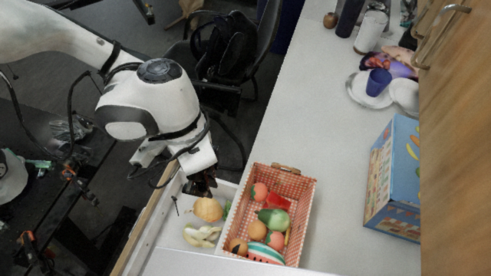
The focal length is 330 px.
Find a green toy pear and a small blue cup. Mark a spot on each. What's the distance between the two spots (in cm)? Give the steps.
Green toy pear: at (275, 224), depth ≈ 84.1 cm
Small blue cup: at (377, 84), depth ≈ 115.3 cm
Gap in the image plane ≈ 55.4 cm
Depth gap = 115.3 - 84.1 = 31.2 cm
Distance = √(gap in the image plane² + depth gap²) = √(55.4² + 31.2²) = 63.6 cm
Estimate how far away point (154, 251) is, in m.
0.189
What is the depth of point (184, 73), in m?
0.545
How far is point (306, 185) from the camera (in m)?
0.907
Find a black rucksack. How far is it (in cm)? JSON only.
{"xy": [228, 67], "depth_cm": 150.1}
